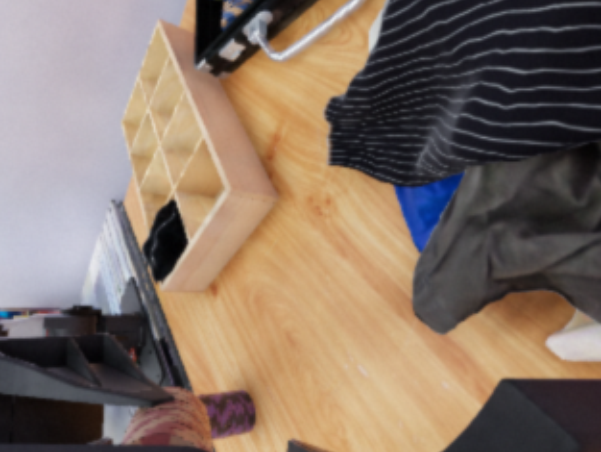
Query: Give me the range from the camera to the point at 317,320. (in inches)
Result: 12.1 inches
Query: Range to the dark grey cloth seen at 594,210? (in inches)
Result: 6.5 inches
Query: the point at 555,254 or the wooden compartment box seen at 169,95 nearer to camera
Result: The point at 555,254
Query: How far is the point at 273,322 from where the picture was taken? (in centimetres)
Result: 34.2 centimetres
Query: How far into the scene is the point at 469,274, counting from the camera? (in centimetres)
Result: 19.1 centimetres
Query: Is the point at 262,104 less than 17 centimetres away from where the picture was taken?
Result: No
